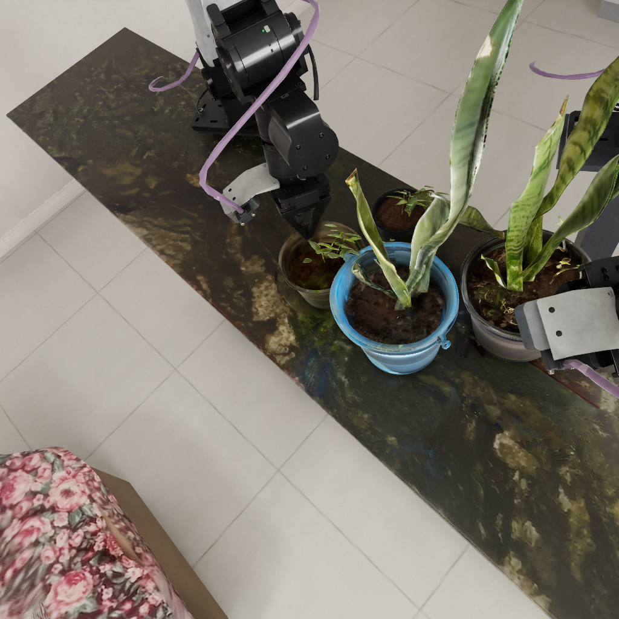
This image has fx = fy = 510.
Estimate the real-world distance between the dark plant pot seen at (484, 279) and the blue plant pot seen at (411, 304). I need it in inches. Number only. 3.4
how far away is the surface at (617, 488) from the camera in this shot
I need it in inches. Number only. 21.3
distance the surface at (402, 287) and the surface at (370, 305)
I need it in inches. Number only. 3.6
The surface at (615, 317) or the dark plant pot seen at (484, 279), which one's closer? surface at (615, 317)
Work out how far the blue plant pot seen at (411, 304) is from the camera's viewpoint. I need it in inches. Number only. 23.5
